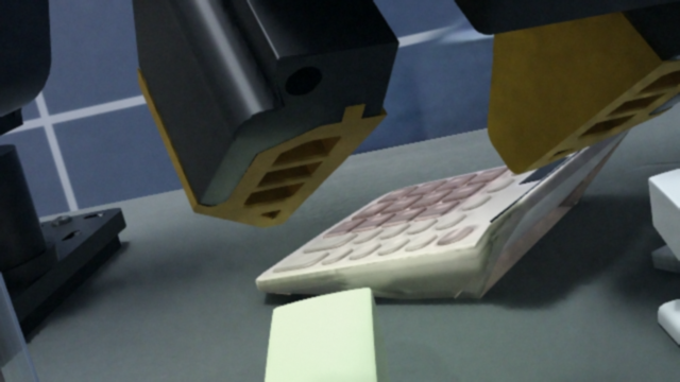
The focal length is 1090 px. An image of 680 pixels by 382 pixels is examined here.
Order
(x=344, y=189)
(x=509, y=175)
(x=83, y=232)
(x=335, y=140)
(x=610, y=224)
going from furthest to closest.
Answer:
(x=344, y=189) → (x=83, y=232) → (x=509, y=175) → (x=610, y=224) → (x=335, y=140)

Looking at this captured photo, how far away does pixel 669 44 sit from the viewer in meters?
0.198

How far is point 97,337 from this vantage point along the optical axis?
0.464m

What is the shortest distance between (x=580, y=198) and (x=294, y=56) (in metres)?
0.354

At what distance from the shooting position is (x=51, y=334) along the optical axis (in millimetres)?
483

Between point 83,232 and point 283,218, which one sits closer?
point 283,218

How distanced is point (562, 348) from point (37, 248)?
0.271 m

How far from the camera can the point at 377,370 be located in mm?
250

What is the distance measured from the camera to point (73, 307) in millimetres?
516

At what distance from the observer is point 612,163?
1.745ft

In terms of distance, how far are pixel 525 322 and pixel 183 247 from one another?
0.817ft

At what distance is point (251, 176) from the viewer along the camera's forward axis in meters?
0.186

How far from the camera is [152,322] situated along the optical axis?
1.531 feet

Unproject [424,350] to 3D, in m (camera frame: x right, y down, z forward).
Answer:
(0.029, 0.054, 0.368)

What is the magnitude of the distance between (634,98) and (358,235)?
0.855 feet

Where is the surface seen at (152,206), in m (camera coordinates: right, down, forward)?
(-0.119, 0.010, 0.688)

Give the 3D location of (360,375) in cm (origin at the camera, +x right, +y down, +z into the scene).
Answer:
(0.5, 4.2, 24.8)

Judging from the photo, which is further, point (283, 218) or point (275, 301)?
point (275, 301)

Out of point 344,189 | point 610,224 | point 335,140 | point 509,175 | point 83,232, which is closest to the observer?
point 335,140

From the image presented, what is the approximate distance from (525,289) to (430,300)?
0.119 feet

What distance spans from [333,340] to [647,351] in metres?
0.114

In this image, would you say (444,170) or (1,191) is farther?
(444,170)

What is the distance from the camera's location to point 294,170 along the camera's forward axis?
19.8cm
